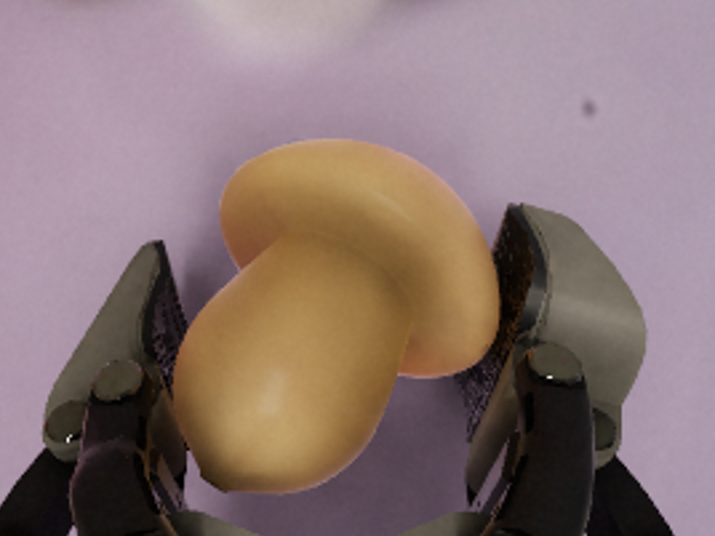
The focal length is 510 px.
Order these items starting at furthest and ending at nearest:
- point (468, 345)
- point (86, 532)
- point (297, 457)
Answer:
1. point (468, 345)
2. point (297, 457)
3. point (86, 532)

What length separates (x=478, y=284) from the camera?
93 mm

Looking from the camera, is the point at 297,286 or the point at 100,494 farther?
the point at 297,286

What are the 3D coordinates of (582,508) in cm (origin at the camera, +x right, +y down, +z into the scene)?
(2.8, 3.0, 6.6)

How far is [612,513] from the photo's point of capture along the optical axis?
8.5 cm

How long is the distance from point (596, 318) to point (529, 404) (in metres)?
0.02

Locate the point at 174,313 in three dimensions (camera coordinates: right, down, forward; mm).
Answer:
(-42, 10, 114)

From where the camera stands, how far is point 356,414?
0.09 meters

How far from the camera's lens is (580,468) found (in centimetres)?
6.9

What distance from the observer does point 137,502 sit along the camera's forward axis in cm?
6.2

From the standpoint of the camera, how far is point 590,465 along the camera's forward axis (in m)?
0.07

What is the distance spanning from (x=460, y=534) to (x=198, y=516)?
1.39 inches

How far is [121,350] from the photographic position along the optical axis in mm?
95

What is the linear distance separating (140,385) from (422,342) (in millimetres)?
60

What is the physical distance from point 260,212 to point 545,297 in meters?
0.06

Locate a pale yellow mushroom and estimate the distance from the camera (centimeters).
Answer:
(406, 273), 9.8 centimeters

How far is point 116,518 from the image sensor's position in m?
0.06

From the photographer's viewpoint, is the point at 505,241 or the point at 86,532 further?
the point at 505,241
